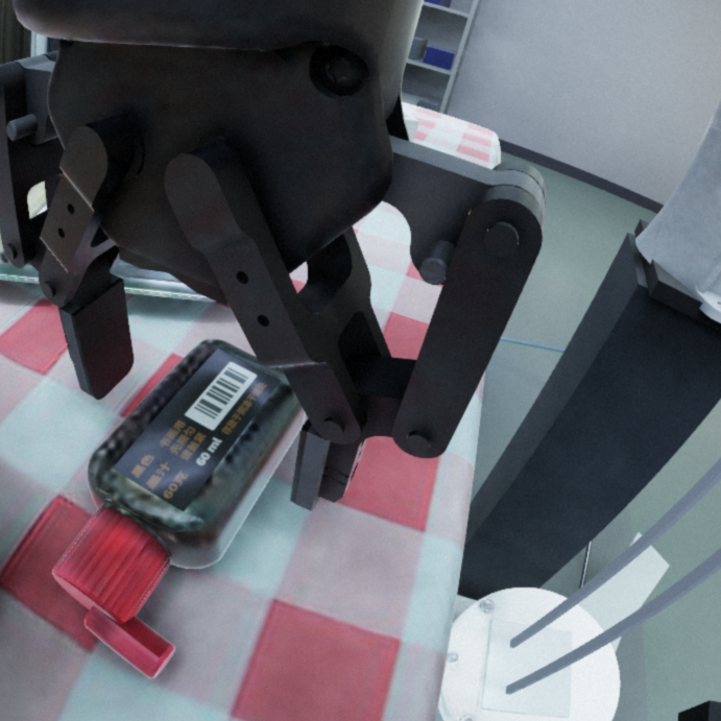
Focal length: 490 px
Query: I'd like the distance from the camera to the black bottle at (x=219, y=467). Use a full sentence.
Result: In camera coordinates, the black bottle at (x=219, y=467) has a depth of 0.136 m.
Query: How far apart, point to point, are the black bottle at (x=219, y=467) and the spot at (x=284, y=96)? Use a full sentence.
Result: Measured in 3D, the distance from the black bottle at (x=219, y=467) to the spot at (x=284, y=96) is 0.102 m.
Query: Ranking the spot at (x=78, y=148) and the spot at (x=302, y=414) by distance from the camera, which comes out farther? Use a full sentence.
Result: Of the spot at (x=78, y=148) and the spot at (x=302, y=414), the more distant from the viewpoint is the spot at (x=302, y=414).
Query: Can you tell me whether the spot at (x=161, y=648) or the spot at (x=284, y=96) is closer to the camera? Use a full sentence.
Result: Looking at the spot at (x=161, y=648) and the spot at (x=284, y=96), the camera sits closer to the spot at (x=284, y=96).
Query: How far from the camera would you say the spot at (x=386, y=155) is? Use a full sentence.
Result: The distance from the camera to the spot at (x=386, y=155) comes out to 0.073 m.
